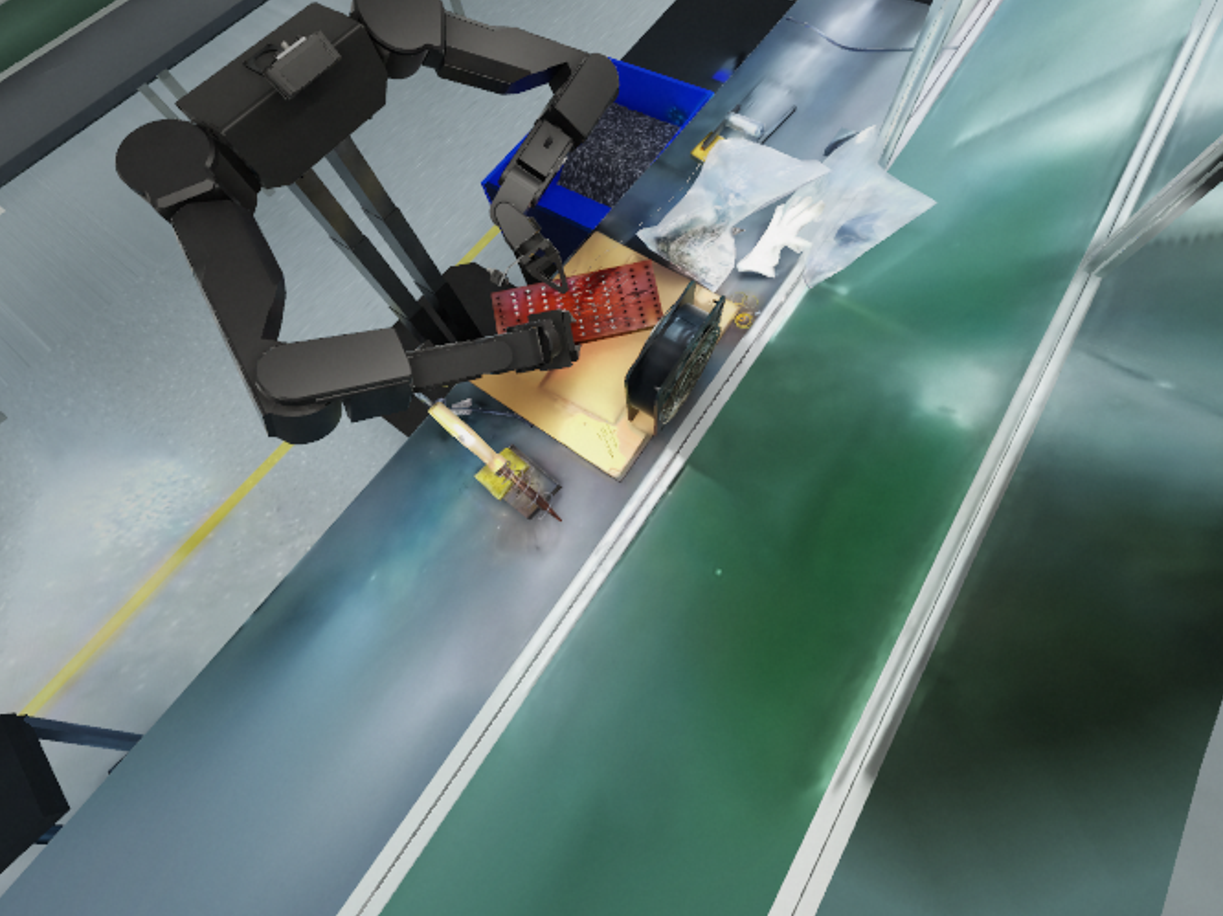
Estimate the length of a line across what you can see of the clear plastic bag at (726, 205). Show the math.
Actual span ~ 32.0 cm
Endpoints: (672, 263), (778, 150)
Span in the image = sqrt((778 - 672)**2 + (263 - 150)**2) = 155 px
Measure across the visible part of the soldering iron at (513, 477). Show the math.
Actual span ~ 28.2 cm
Endpoints: (433, 406), (561, 519)
Span in the image = sqrt((561 - 433)**2 + (519 - 406)**2) = 171 px
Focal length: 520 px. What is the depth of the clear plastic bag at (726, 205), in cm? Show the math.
Depth = focal length * actual span / span in the image = 520 * 32.0 / 155 = 107.4 cm
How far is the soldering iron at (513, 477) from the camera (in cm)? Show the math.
Depth = focal length * actual span / span in the image = 520 * 28.2 / 171 = 85.8 cm
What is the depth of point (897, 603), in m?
0.815
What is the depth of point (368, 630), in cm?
86.3
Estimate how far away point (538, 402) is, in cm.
99.7
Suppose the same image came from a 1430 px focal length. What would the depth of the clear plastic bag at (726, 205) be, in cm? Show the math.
Depth = focal length * actual span / span in the image = 1430 * 32.0 / 155 = 295.2 cm
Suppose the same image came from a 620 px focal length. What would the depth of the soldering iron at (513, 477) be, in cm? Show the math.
Depth = focal length * actual span / span in the image = 620 * 28.2 / 171 = 102.2 cm
